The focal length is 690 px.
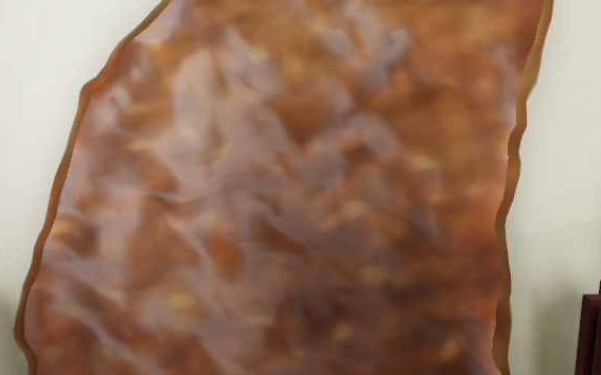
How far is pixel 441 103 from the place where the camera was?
0.086 metres

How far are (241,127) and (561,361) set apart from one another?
58 millimetres

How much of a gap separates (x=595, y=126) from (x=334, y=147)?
4.2 cm

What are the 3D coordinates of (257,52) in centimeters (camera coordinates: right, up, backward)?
(-0.5, 1.6, -8.5)

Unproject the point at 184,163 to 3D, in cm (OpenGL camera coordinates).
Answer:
(-1.4, 0.3, -8.5)

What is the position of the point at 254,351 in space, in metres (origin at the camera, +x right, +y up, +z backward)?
(-0.006, -0.020, -0.083)

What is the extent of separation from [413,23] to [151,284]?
45 millimetres

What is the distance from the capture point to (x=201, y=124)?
3.35 inches

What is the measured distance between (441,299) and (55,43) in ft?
0.211

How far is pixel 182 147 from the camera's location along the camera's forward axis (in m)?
0.085

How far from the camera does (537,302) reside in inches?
3.96

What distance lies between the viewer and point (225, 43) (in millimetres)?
85

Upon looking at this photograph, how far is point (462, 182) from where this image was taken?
0.279 feet

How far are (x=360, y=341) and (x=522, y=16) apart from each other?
0.045m

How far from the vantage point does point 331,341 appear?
8.4 centimetres

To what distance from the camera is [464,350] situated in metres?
0.083

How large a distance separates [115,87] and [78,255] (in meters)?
0.021

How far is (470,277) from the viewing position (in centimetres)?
8.4
